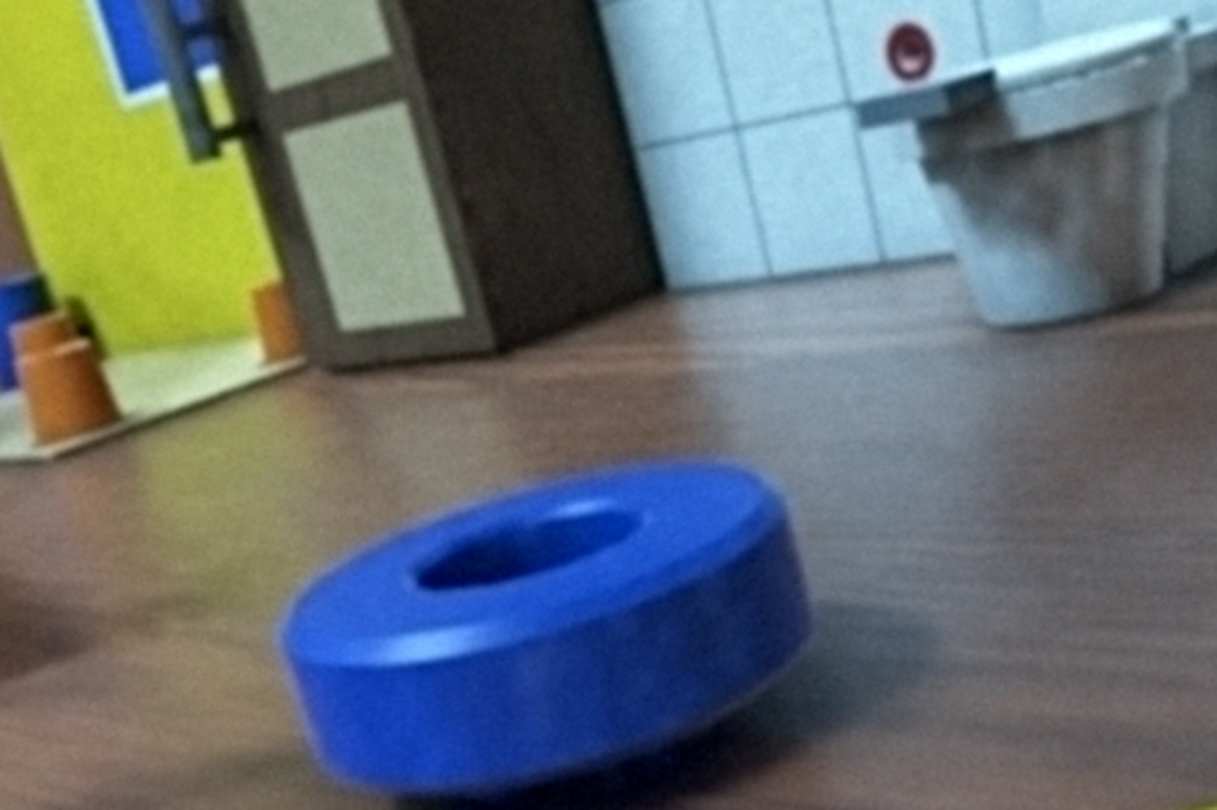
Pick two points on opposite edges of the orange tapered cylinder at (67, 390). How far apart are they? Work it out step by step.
Physical span: about 3.0 cm
Edge pixels: (55, 347), (81, 436)
Span in pixels = sqrt((81 - 55)^2 + (436 - 347)^2) = 93 px
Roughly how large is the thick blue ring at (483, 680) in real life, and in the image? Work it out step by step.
Physical span: about 5.6 cm
Edge pixels: (303, 717), (802, 567)
Span in pixels = sqrt((802 - 303)^2 + (717 - 567)^2) = 521 px
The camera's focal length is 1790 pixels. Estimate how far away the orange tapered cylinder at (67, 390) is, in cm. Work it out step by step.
Distance = focal length * physical span / span in pixels = 1790 * 3.0 / 93 = 57.7 cm
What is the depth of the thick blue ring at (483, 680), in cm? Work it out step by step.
Distance = focal length * physical span / span in pixels = 1790 * 5.6 / 521 = 19.2 cm
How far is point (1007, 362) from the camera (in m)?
0.354
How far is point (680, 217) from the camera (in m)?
0.570
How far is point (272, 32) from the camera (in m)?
0.554
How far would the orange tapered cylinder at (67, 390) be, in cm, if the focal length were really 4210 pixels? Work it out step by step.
Distance = focal length * physical span / span in pixels = 4210 * 3.0 / 93 = 135.8 cm
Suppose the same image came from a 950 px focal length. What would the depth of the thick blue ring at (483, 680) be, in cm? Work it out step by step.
Distance = focal length * physical span / span in pixels = 950 * 5.6 / 521 = 10.2 cm
